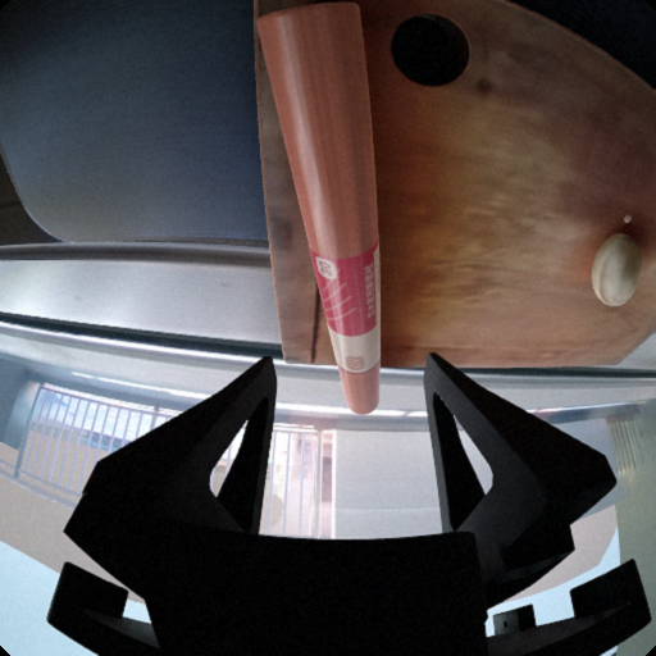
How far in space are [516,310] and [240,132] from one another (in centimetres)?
20.9

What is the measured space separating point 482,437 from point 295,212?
0.405ft

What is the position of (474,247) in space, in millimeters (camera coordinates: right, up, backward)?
(80, 44, -156)

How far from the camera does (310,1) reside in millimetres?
65

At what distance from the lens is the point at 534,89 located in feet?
0.27

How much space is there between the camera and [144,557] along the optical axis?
0.112 feet

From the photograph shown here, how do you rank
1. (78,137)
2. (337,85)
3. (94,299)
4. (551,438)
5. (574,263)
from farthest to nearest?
(94,299) > (574,263) > (78,137) > (337,85) > (551,438)

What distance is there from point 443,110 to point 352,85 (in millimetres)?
48

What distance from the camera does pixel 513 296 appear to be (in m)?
0.19

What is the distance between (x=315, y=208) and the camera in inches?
4.26

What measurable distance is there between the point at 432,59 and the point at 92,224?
0.22 meters

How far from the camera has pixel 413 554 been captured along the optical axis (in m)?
0.03

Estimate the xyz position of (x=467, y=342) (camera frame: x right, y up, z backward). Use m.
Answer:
(0.110, -0.012, -0.233)

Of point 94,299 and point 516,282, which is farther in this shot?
point 94,299

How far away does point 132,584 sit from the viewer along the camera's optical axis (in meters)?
0.03

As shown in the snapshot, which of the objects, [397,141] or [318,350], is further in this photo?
[318,350]

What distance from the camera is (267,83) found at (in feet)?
0.30
